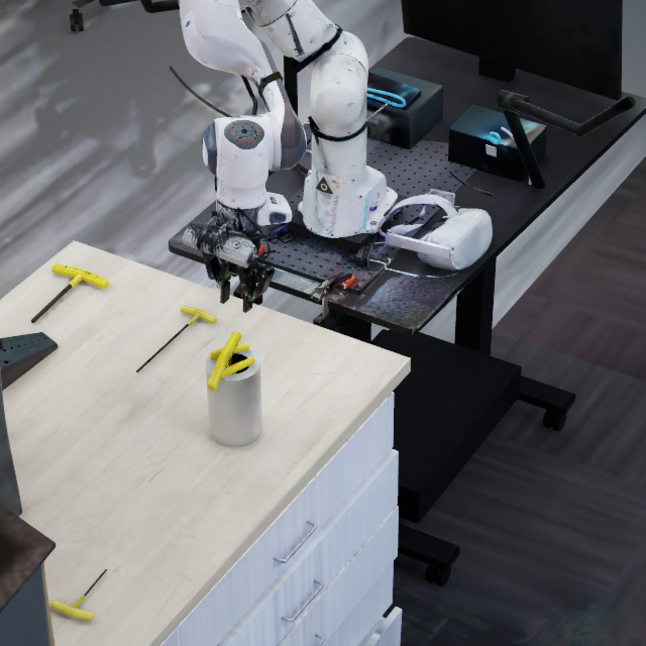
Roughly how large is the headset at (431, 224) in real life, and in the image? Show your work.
Physical size ~ 21.0 cm
Opposite edges: (393, 205), (485, 252)
Size in the image = sqrt((485 - 393)**2 + (252 - 205)**2) = 103 px
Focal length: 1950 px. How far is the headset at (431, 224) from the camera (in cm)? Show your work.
Depth = focal length * physical size / size in the image = 1950 * 21.0 / 103 = 397.6 cm
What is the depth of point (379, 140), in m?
4.352
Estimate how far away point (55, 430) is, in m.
3.606
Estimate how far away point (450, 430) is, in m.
4.662
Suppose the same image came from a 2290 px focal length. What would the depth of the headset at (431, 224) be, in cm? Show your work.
Depth = focal length * physical size / size in the image = 2290 * 21.0 / 103 = 466.9 cm
